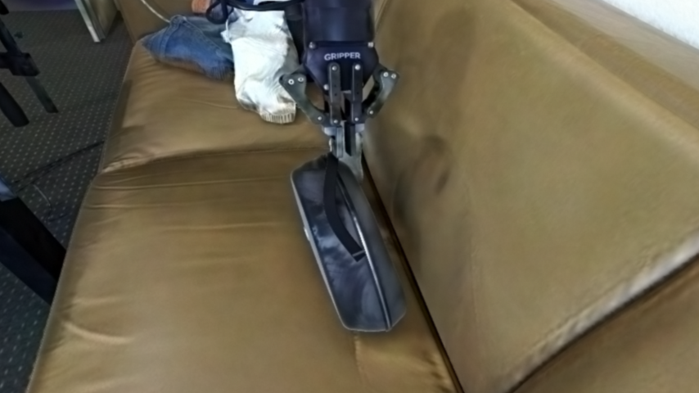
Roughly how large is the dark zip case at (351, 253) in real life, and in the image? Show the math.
Physical size ≈ 24.3 cm
Edge pixels: (313, 159), (382, 330)
Size in pixels = √((382 − 313)² + (330 − 159)²) = 184 px
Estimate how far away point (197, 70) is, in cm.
91.5
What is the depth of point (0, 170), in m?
1.240
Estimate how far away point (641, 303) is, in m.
0.278
